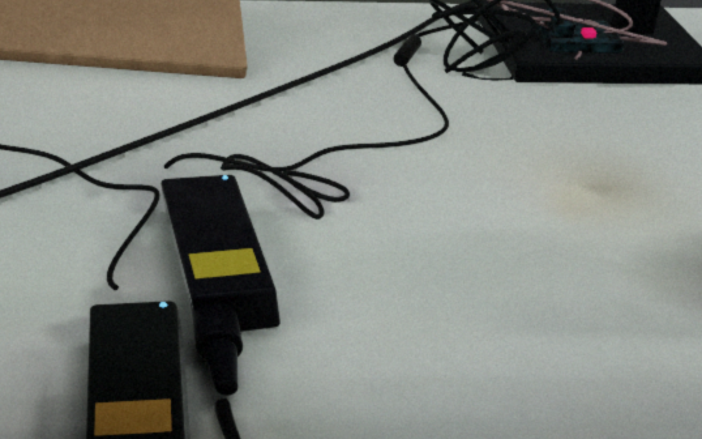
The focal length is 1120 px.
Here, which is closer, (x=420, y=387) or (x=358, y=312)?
(x=420, y=387)

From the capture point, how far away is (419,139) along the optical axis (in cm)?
75.6

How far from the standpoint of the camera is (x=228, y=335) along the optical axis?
0.53 meters

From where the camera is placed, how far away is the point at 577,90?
0.85m

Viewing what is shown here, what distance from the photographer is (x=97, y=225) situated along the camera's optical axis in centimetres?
64.2

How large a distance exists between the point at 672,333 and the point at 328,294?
7.24 inches

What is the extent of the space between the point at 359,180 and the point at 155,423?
0.28 metres

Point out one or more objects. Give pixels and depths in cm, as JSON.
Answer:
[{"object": "power brick", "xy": [141, 421], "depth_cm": 46.6}]

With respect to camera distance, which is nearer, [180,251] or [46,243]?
[180,251]

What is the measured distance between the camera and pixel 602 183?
2.392ft

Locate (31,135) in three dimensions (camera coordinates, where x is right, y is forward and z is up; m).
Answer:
(-0.207, 0.726, 0.055)

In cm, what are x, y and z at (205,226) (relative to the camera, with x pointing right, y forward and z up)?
(-7.7, 59.7, -0.4)

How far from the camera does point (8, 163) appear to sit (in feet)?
2.27

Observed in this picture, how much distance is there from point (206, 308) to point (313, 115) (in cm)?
26.6

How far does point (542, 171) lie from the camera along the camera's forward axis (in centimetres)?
73.6

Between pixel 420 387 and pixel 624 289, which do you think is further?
pixel 624 289

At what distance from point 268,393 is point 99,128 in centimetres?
28.4

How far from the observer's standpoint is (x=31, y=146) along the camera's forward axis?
713 millimetres
